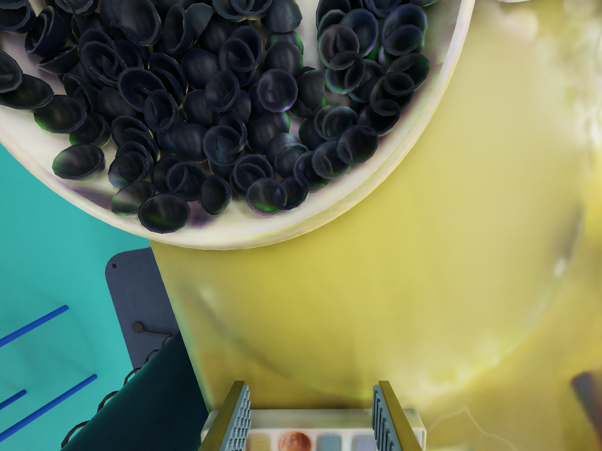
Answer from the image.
What is the distance between the camera and the spot at 249,203? 88 mm
depth from camera for the spot at 299,238 110 mm
Give me the range from the camera to the spot at 430,361. 115 mm
Are the camera and the spot at 438,390 separated by more than 200 mm? no
distance from camera to the spot at 395,118? 78 mm
How far does the spot at 143,18 sit from the spot at 249,203? 82 mm
Tell me the distance from the viewpoint to the spot at 431,266. 108 mm
Could you estimate how far the spot at 143,18 is from the camera? 90 mm
